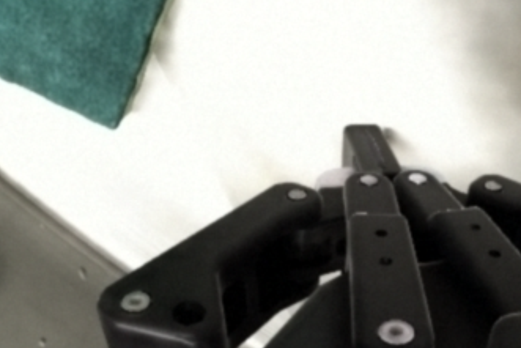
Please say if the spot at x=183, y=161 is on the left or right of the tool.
left
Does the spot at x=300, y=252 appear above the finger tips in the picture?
no
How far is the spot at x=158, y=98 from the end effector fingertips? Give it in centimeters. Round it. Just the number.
7
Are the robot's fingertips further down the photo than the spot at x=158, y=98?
yes
